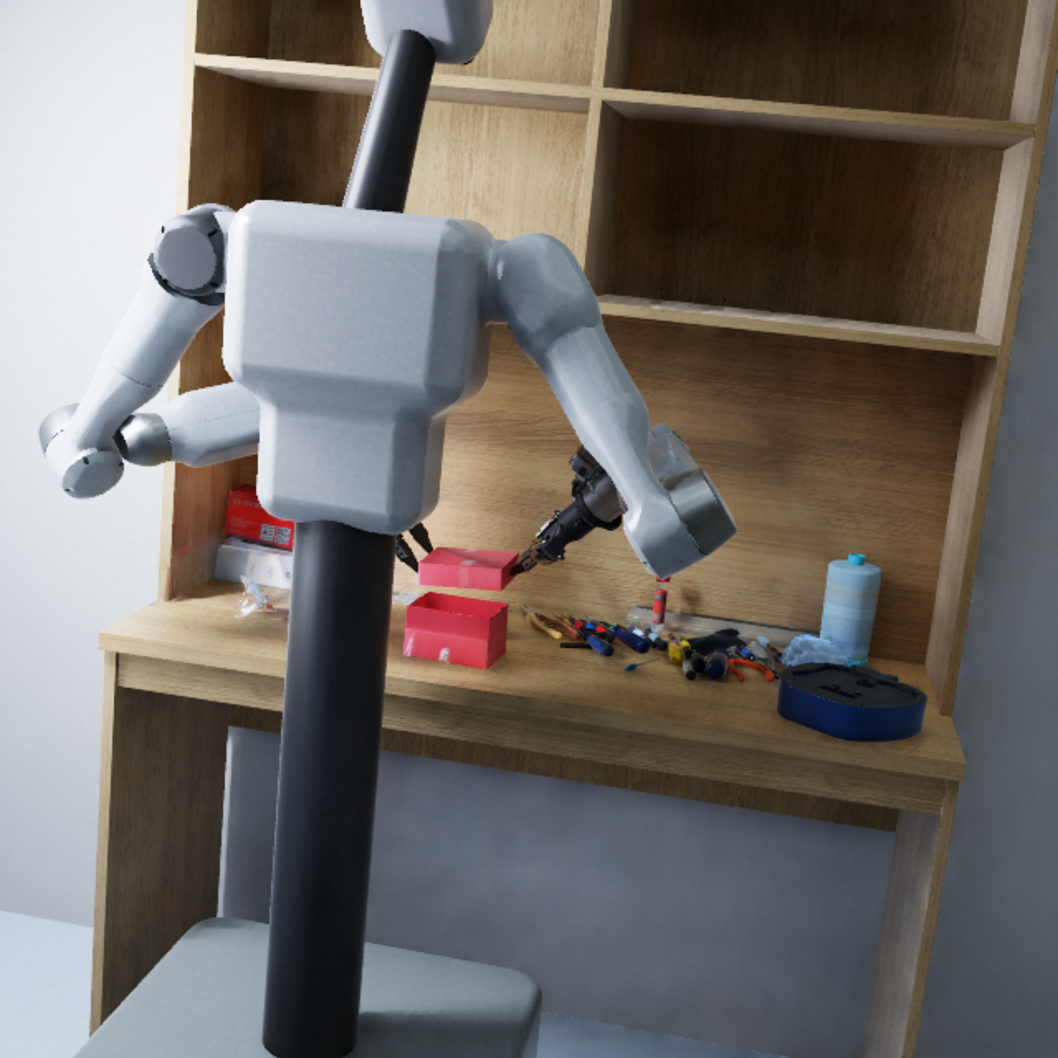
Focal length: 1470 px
- For a two-finger grasp, how wide is the open red box at (463, 629) (m)? Return JSON.
- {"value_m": 0.15}
- Depth reading at the open red box at (463, 629) (m)? Return JSON.
- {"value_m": 2.08}
